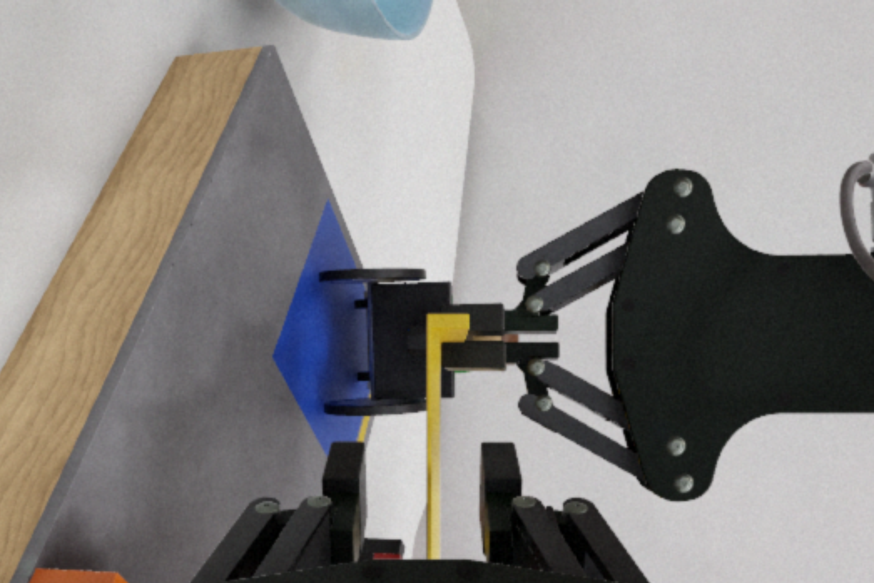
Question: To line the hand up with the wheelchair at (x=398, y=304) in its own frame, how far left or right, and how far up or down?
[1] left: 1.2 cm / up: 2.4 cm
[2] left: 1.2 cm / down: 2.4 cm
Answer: 2

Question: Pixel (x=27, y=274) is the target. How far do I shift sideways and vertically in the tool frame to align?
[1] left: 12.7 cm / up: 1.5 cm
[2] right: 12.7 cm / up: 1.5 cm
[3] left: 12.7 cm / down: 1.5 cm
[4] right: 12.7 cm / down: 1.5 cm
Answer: 1

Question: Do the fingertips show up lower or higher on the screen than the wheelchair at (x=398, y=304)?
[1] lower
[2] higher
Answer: 1

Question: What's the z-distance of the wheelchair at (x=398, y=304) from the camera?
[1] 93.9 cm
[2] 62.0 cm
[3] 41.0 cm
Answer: 3

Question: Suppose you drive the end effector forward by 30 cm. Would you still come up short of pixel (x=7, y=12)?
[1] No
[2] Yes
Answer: 1

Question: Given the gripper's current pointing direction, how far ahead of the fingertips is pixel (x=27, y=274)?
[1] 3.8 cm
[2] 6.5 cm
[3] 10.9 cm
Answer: 3

